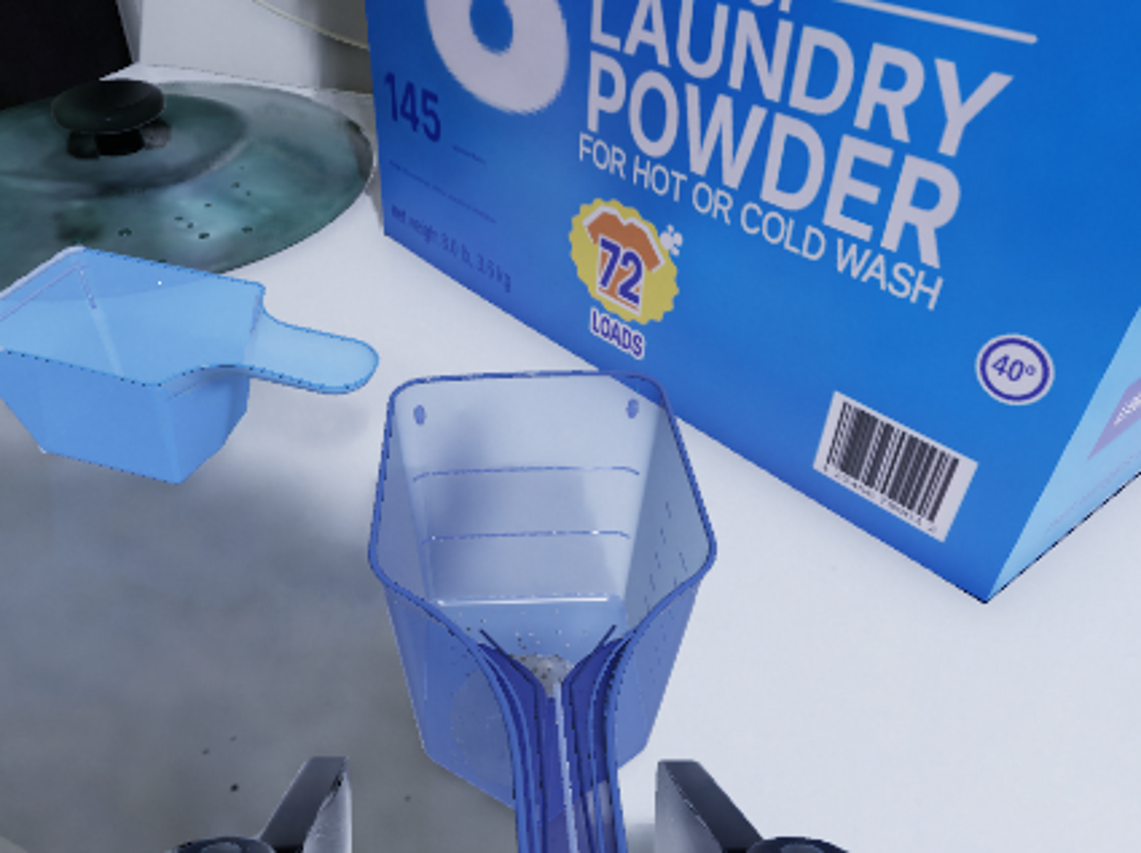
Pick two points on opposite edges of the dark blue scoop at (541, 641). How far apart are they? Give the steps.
Physical size ≈ 5.6 cm
Edge pixels: (395, 641), (681, 641)
Apparent size = 681 − 395 = 286 px
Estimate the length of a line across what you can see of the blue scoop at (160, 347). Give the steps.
Physical size ≈ 7.0 cm
Edge pixels: (135, 474), (177, 265)
Apparent size = √((177 − 135)² + (474 − 265)²) = 213 px
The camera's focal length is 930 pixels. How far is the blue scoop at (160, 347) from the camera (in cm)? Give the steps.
Depth = focal length × physical size ÷ apparent size = 930 × 7.0 ÷ 213 = 30.6 cm
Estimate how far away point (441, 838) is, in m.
0.206
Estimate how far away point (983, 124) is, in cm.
19.2
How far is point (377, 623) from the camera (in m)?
0.250
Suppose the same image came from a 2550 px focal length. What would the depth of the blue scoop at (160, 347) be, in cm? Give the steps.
Depth = focal length × physical size ÷ apparent size = 2550 × 7.0 ÷ 213 = 83.8 cm
